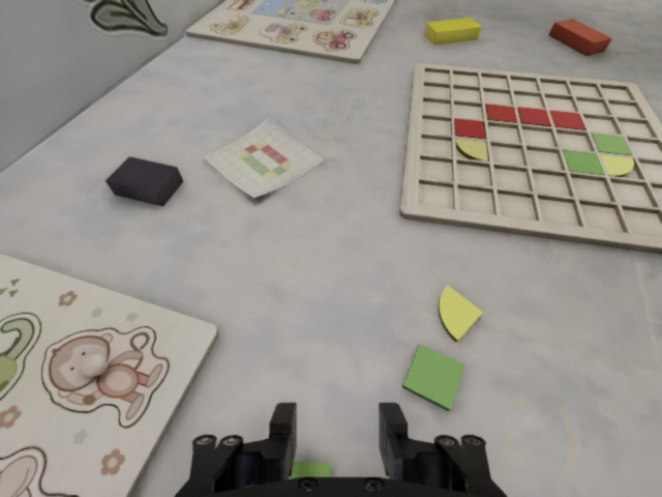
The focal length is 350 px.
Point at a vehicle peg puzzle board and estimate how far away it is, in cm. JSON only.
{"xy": [323, 16], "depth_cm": 45.4}
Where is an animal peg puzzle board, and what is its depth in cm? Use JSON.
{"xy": [29, 410], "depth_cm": 17.3}
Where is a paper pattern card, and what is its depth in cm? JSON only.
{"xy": [259, 166], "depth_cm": 28.9}
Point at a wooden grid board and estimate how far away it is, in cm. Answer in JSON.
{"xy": [604, 216], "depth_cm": 25.3}
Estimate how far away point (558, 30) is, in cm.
42.0
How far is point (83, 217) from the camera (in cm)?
25.6
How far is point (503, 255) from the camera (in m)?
0.236
